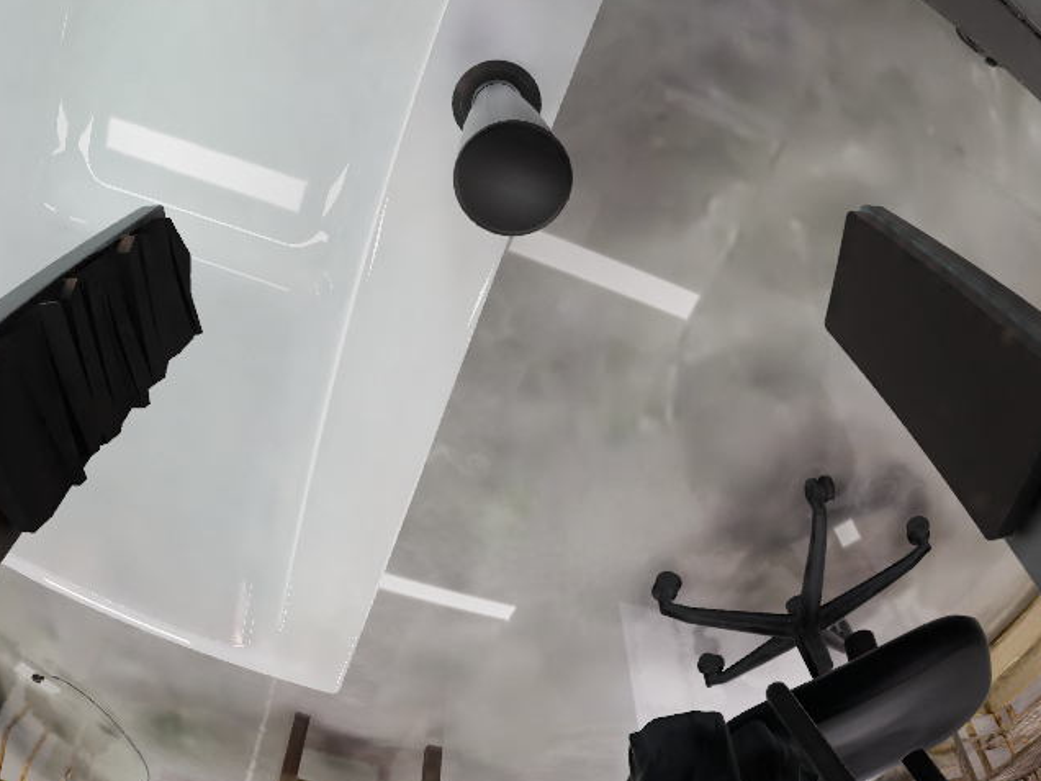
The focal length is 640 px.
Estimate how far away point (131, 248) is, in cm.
7.0
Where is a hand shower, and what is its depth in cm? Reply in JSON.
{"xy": [495, 182], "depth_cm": 14.7}
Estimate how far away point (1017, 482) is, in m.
0.046
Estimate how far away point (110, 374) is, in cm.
6.7
